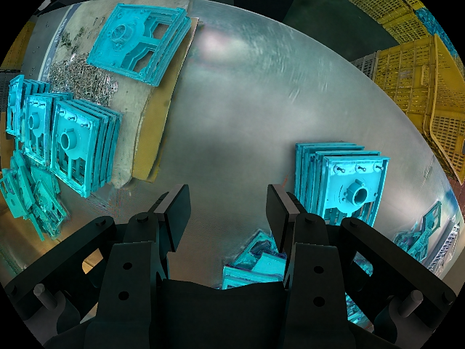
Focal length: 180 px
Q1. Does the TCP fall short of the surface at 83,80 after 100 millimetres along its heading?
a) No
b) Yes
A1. b

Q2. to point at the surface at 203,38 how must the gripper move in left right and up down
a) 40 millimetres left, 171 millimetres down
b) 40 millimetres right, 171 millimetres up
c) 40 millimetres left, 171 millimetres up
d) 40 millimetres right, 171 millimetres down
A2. c

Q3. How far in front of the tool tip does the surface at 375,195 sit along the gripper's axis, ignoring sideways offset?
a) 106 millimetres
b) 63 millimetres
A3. b

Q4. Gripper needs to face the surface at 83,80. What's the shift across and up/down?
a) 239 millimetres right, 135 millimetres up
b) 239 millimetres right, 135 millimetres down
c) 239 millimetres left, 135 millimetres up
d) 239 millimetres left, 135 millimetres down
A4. c

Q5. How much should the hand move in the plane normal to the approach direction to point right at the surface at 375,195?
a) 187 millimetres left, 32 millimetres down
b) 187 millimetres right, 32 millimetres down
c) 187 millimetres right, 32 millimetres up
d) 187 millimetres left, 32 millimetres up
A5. b

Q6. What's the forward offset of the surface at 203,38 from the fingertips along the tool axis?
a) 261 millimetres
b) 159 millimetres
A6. b

